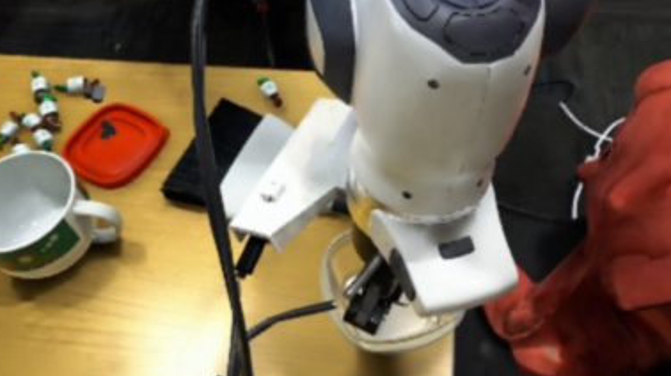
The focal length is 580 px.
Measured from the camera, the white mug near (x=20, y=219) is 25.0 in away.
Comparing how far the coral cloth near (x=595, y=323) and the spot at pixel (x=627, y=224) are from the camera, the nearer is the spot at pixel (x=627, y=224).
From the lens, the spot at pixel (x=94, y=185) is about 26.3 in away.
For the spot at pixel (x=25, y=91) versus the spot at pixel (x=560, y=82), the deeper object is the spot at pixel (x=560, y=82).
